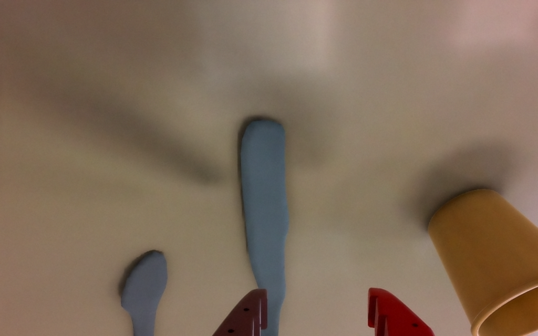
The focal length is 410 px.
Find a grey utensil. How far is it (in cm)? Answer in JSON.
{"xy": [262, 145], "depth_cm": 13.3}
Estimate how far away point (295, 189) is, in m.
0.16
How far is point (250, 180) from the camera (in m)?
0.14
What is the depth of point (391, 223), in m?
0.18
